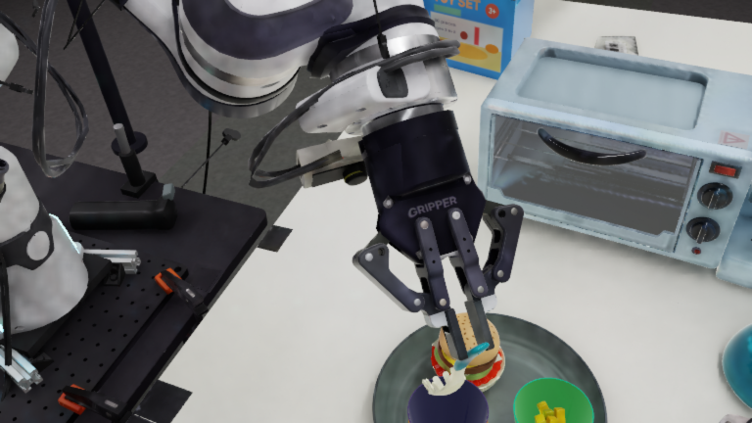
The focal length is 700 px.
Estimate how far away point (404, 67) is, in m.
0.47
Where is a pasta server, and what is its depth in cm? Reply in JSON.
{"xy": [458, 365], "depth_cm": 54.2}
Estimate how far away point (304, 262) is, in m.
0.98
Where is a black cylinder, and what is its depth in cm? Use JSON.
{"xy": [115, 219], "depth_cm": 109.3}
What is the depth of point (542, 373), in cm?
81.1
